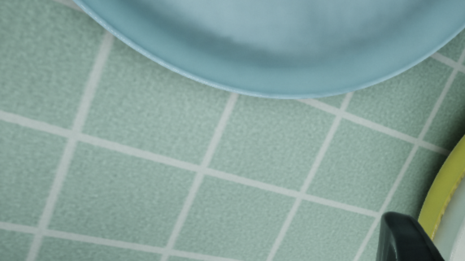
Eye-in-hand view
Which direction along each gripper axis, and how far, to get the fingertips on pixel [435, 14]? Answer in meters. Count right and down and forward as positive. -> [+0.016, -0.060, +0.057]
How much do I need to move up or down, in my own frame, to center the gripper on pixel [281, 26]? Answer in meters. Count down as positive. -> -0.056
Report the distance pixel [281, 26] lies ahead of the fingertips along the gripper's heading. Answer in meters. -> 0.044
